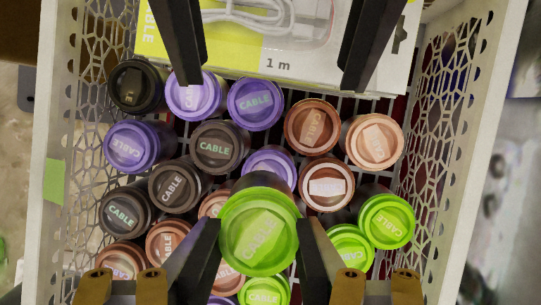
The z-distance from the camera to the white basket seen at 510,25 is 0.217 m.
The distance between the lens and the spot at 205,97 is 0.307 m.
The distance between the lens and the green-lidded canister seen at 268,250 is 0.187 m.
